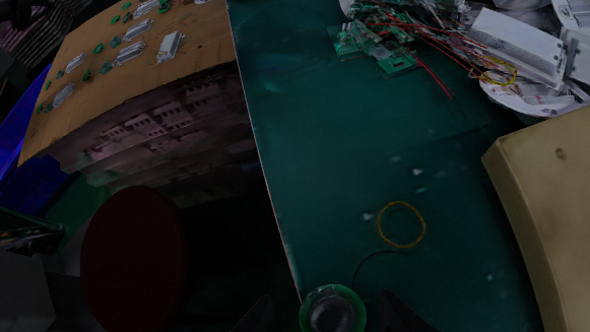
### How far should the end effector advance along its axis to be level with the green circuit board seen at (390, 65)?
84 mm from the fingertips.

### Please say distance from gripper finger tip until pixel (347, 135).
Looks like 81 mm.

### wrist view, how much up or down to line the jaws with the green circuit board seen at (390, 65)?
93 mm up in the wrist view.

